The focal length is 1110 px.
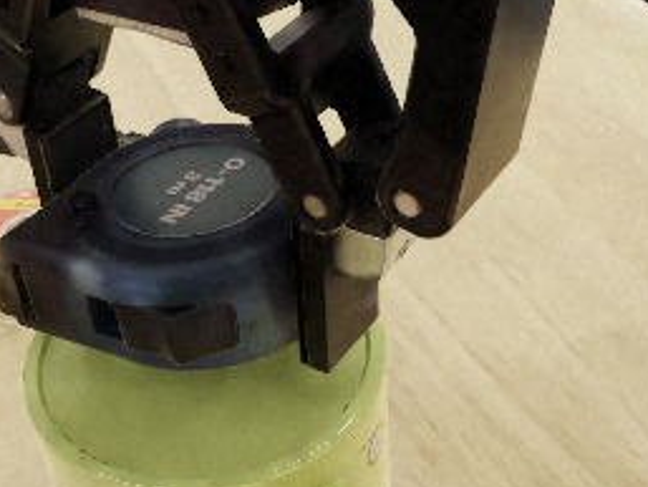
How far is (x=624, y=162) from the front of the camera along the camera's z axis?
1.512ft

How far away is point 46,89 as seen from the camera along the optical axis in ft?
0.758

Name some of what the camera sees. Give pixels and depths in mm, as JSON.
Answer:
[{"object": "black tape measure", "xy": [97, 271], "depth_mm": 214}]

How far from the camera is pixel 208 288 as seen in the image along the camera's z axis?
0.209m

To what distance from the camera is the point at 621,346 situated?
1.250ft

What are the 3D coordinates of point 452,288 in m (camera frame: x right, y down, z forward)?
(0.046, 0.017, 0.407)

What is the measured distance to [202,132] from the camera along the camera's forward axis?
9.83 inches

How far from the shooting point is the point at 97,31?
0.755ft

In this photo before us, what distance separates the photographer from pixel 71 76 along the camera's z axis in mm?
237

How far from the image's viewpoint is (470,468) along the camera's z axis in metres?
0.343

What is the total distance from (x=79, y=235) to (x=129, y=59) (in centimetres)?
34.3

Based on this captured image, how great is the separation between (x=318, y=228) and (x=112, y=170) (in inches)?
2.44

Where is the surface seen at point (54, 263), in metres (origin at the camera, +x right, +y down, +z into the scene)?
(-0.054, 0.004, 0.218)
